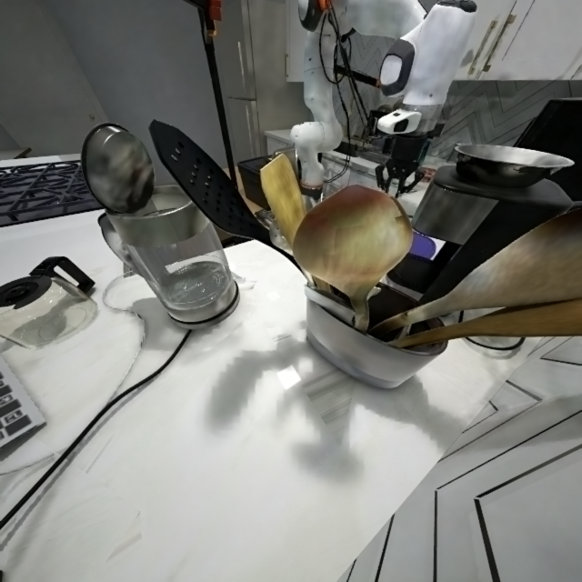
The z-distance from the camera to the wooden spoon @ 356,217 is 11.0cm.
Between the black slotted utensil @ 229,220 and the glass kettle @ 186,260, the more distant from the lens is the glass kettle.
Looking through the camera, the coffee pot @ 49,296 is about 33.8cm away.
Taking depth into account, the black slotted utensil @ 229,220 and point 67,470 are 39.2cm apart.
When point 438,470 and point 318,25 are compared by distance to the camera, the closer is point 438,470.
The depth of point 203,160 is 17.9cm.
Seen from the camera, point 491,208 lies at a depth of 26.7cm.
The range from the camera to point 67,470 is 24.8cm.
